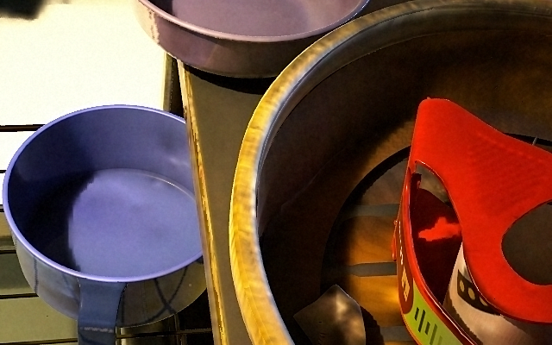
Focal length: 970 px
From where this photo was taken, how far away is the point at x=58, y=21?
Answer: About 822 millimeters
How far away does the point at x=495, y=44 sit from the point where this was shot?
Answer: About 410 millimeters
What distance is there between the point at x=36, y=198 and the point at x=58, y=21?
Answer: About 369 millimeters
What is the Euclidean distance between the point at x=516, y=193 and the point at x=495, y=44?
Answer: About 119 millimeters
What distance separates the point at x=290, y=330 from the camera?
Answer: About 335 millimeters
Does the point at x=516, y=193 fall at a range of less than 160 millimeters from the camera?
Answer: No
